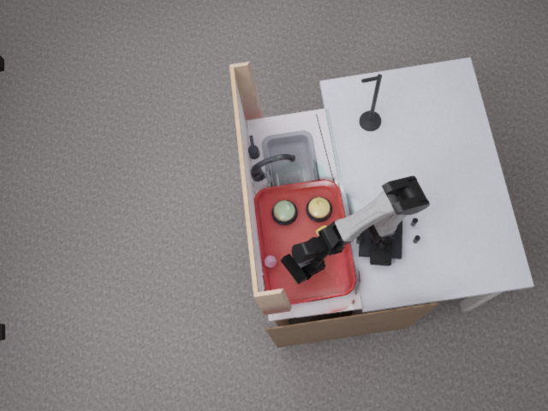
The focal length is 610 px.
Tell me how far into the scene the spot at pixel [357, 5] sits, measured from the camera. [feet] Number only.
=> 10.4
Give me the depth of the yellow button at [322, 205]. [feet] Number only.
=> 6.7
which one closer to camera, the spot at pixel [496, 131] or the green button at [286, 210]?
=> green button at [286, 210]
How far from the camera would you say the spot at pixel [91, 111] is, in feet? Number only.
=> 10.1
Quick one: depth of the spot at pixel [384, 40], in feet? Number only.
=> 10.2
How far would I have to move to get from the yellow button at [322, 205] to the spot at pixel [91, 111] in a straight line, in feet? Number only.
=> 5.2
I need to know: is the spot at pixel [450, 371] over 4 ft from the camera? Reply YES or NO.
=> YES
